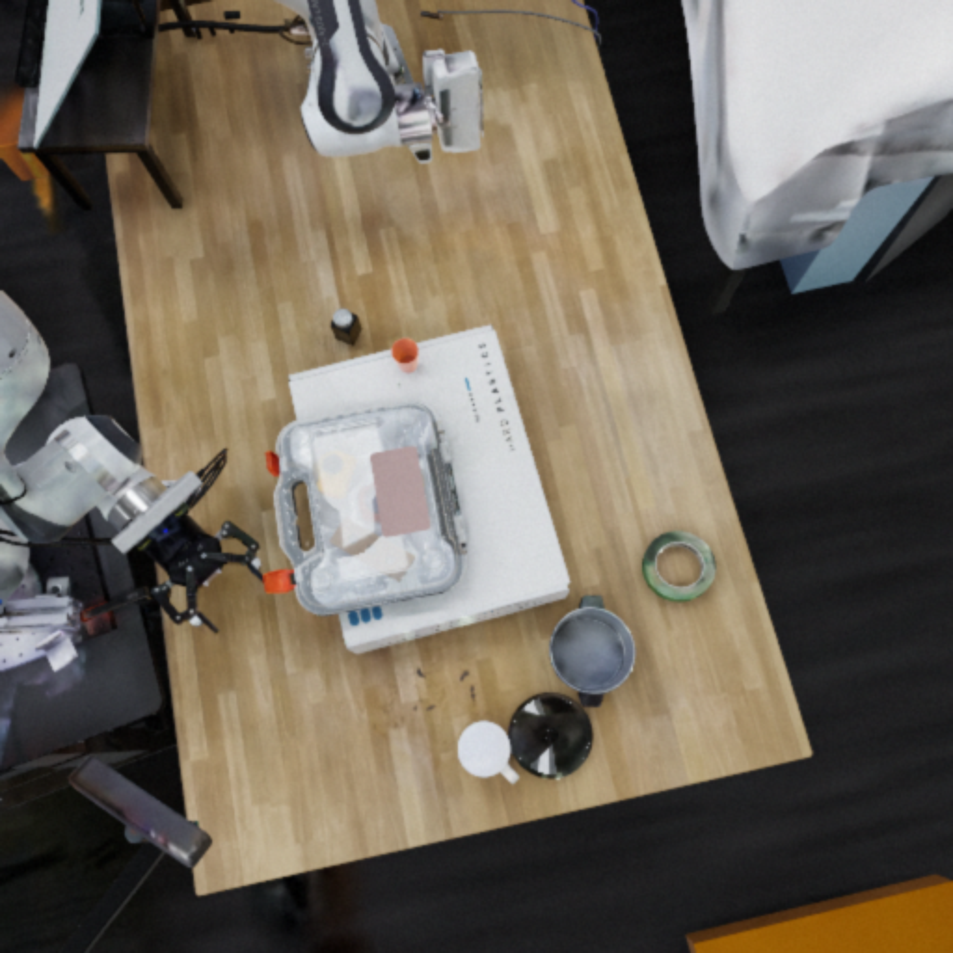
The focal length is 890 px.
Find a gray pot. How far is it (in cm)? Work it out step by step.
Location: (583, 644)
Edges: (562, 617), (621, 684)
Size in the image = √((621 - 562)² + (684 - 617)²) = 89 px
True size ≈ 12.7 cm
Depth = focal length · true size / size in the image = 890 · 12.7 / 89 = 127.0 cm
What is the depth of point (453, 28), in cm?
165.6
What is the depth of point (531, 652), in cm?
135.2
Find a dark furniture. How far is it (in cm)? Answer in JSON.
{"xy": [97, 105], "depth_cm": 140.0}
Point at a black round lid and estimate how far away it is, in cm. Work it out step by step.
Location: (548, 719)
Edges: (521, 705), (580, 764)
Size in the image = √((580 - 521)² + (764 - 705)²) = 83 px
True size ≈ 12.0 cm
Depth = focal length · true size / size in the image = 890 · 12.0 / 83 = 128.7 cm
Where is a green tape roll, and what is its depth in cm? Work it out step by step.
Location: (704, 559)
Edges: (653, 541), (703, 591)
Size in the image = √((703 - 653)² + (591 - 541)²) = 71 px
True size ≈ 10.5 cm
Depth = focal length · true size / size in the image = 890 · 10.5 / 71 = 131.6 cm
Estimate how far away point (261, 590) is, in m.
1.389
